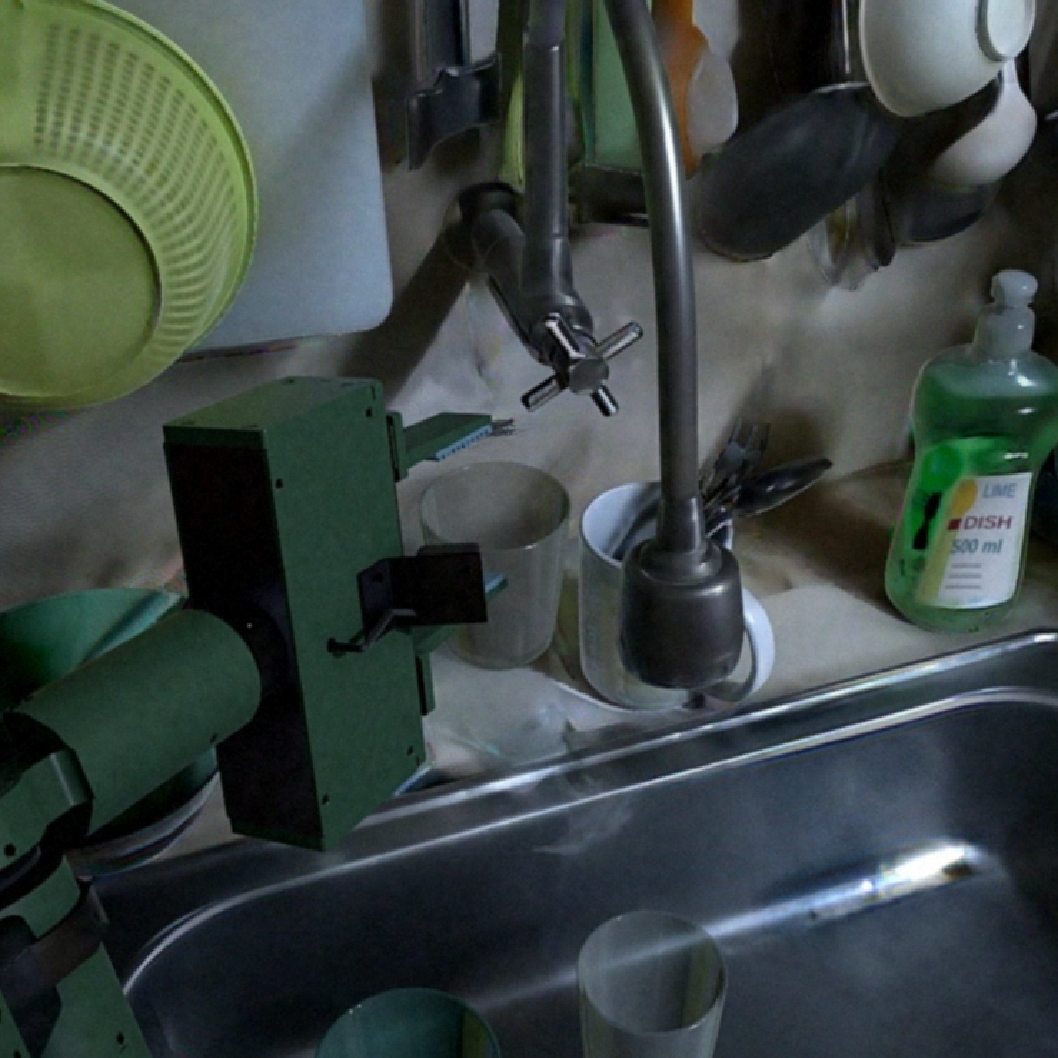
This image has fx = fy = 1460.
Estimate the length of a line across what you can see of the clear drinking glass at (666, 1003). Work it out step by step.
Actual size ≈ 6.6 cm
Endpoints: (579, 1003), (723, 1003)
Apparent size = 723 - 579 = 144 px
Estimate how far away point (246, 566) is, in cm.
48.6
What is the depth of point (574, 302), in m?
0.676
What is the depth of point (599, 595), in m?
0.764
